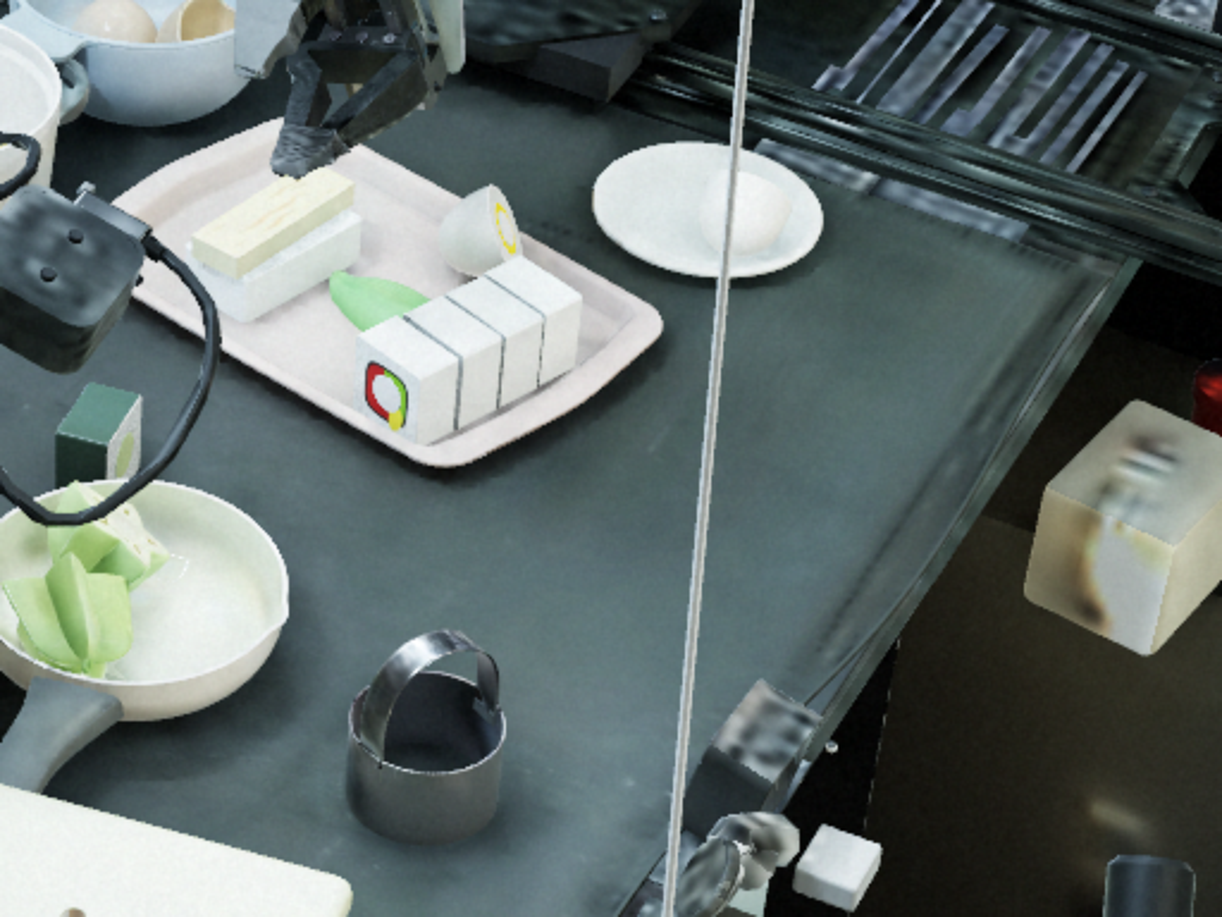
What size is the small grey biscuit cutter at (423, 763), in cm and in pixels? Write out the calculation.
Actual size: about 7.9 cm
Edges: (418, 844), (434, 630)
Size in pixels = sqrt((434 - 418)^2 + (844 - 630)^2) = 215 px
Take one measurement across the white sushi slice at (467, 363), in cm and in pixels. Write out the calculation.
Actual size: about 5.1 cm
Edges: (436, 298), (491, 412)
Size in pixels = sqrt((491 - 436)^2 + (412 - 298)^2) = 127 px
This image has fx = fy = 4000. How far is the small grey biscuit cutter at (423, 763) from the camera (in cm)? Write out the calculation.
Distance = focal length * actual size / size in pixels = 4000 * 7.9 / 215 = 147.0 cm
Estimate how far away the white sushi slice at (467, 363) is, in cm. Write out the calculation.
Distance = focal length * actual size / size in pixels = 4000 * 5.1 / 127 = 160.6 cm
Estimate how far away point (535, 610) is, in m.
1.514
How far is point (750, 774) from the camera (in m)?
1.385
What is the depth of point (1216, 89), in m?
1.856
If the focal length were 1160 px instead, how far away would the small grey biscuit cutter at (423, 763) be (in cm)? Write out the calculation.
Distance = focal length * actual size / size in pixels = 1160 * 7.9 / 215 = 42.6 cm
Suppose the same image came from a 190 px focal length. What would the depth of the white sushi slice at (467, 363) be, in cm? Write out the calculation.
Distance = focal length * actual size / size in pixels = 190 * 5.1 / 127 = 7.6 cm
